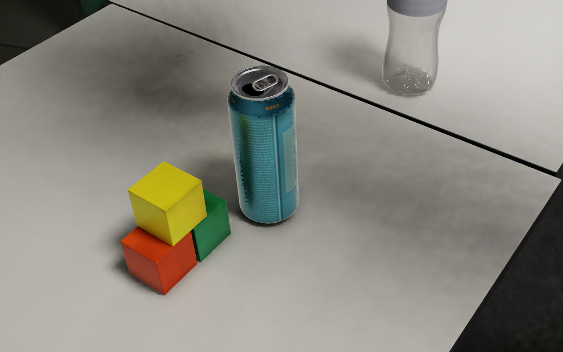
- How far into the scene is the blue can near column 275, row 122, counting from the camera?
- Approx. 629 millimeters
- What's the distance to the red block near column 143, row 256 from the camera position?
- Approx. 637 millimeters
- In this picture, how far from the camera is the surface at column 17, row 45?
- Approx. 1680 millimeters
